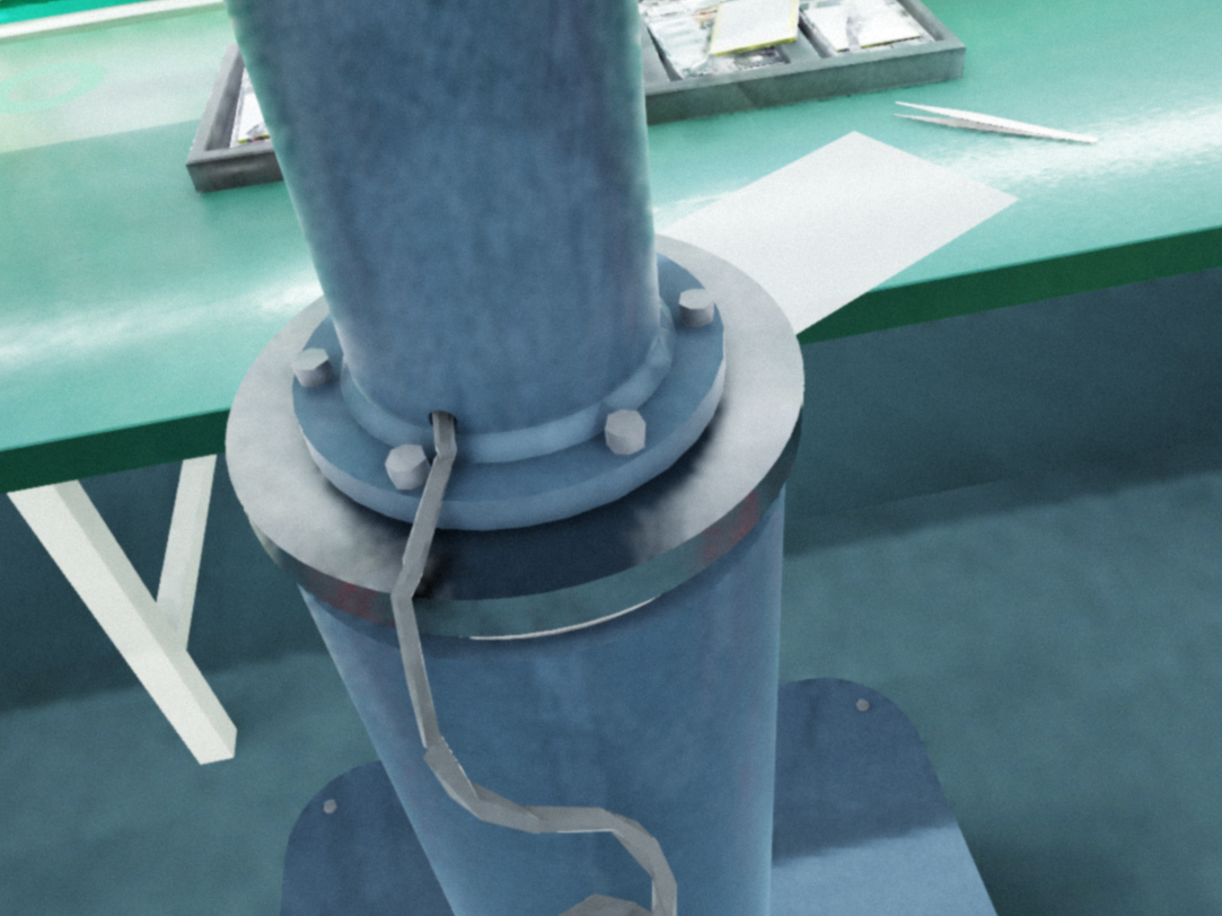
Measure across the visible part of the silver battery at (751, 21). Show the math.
Physical size ≈ 5.9 cm
Endpoints: (714, 29), (798, 12)
Apparent size = sqrt((798 - 714)^2 + (29 - 12)^2) = 86 px
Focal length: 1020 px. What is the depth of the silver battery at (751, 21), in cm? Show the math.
Depth = focal length * physical size / apparent size = 1020 * 5.9 / 86 = 70.0 cm
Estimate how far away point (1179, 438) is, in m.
1.431
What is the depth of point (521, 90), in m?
0.194
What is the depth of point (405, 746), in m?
0.307
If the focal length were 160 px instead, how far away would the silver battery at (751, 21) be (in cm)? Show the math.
Depth = focal length * physical size / apparent size = 160 * 5.9 / 86 = 11.0 cm
